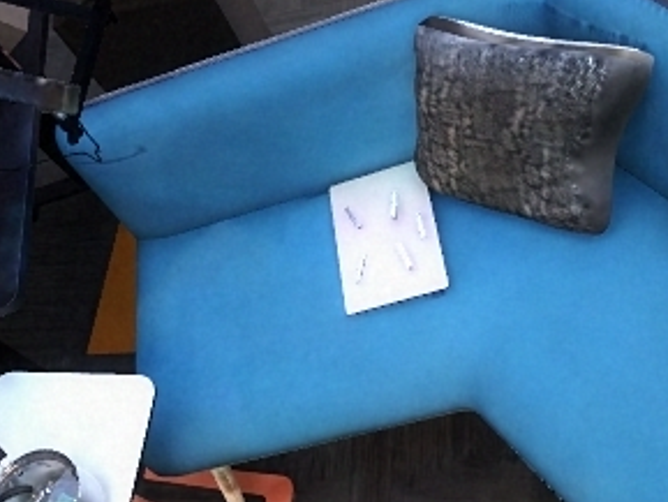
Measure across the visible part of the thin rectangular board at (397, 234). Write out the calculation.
Real size ≈ 20.2 cm
Opposite edges: (337, 248), (436, 226)
Size in the image = √((436 - 337)² + (248 - 226)²) = 101 px
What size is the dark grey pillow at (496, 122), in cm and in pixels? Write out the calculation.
Real size ≈ 35.7 cm
Opposite edges: (416, 109), (619, 142)
Size in the image = √((619 - 416)² + (142 - 109)²) = 206 px
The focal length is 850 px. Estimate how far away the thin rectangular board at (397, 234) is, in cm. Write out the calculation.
Distance = focal length × real size / size in the image = 850 × 20.2 / 101 = 170.0 cm
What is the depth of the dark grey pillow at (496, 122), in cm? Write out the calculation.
Distance = focal length × real size / size in the image = 850 × 35.7 / 206 = 147.3 cm
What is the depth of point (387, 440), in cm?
195.2
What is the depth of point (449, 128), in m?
1.533
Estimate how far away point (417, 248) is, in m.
1.635
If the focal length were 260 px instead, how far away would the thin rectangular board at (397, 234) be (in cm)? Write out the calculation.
Distance = focal length × real size / size in the image = 260 × 20.2 / 101 = 52.0 cm
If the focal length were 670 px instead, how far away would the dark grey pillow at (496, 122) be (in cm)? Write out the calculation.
Distance = focal length × real size / size in the image = 670 × 35.7 / 206 = 116.1 cm
